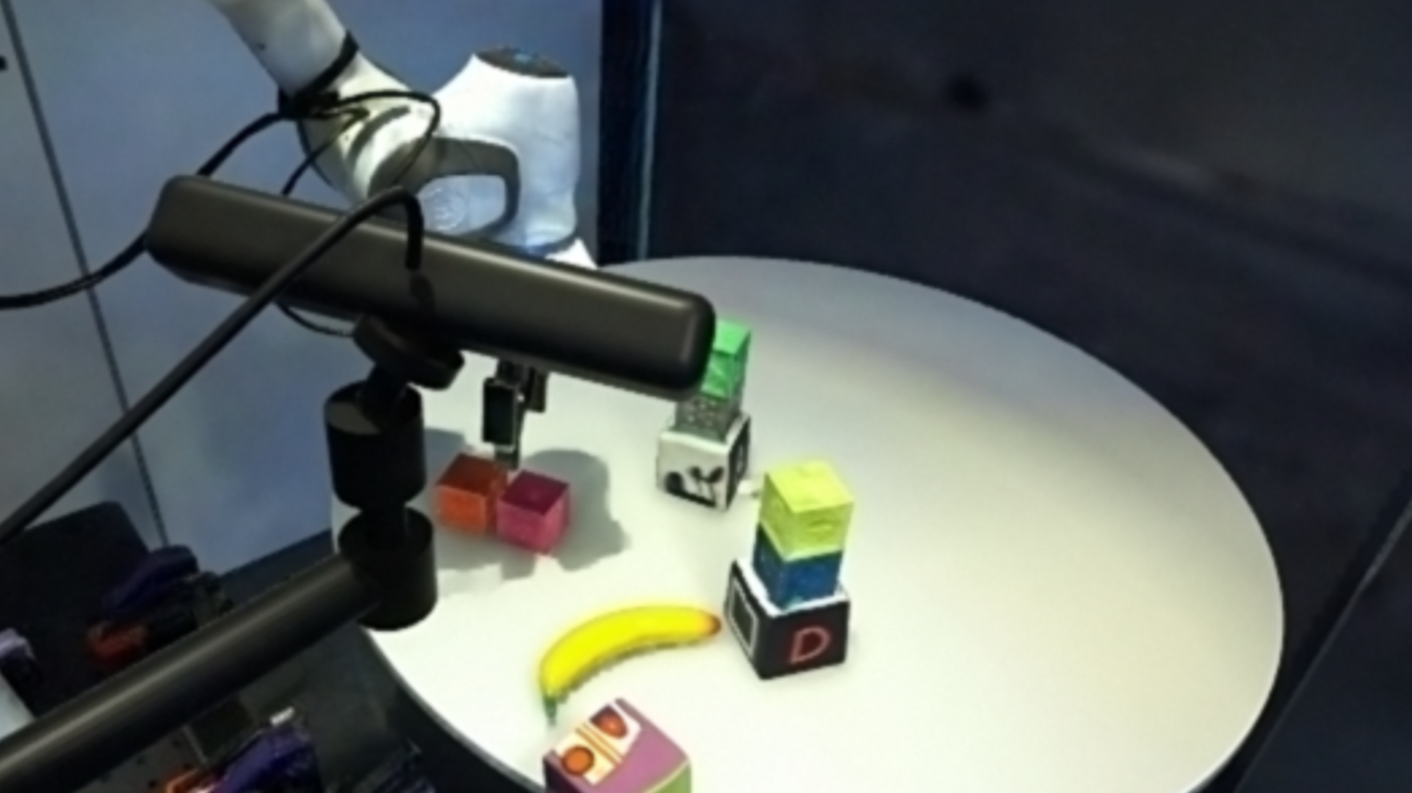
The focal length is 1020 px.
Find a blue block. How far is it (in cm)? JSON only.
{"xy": [808, 573], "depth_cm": 84.1}
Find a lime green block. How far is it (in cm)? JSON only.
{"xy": [789, 494], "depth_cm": 81.2}
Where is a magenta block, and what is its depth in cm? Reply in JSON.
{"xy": [544, 513], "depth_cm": 97.4}
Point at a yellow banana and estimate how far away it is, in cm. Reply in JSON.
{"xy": [576, 662], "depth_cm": 86.0}
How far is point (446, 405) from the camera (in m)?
1.208
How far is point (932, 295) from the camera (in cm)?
148.6
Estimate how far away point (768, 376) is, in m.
1.290
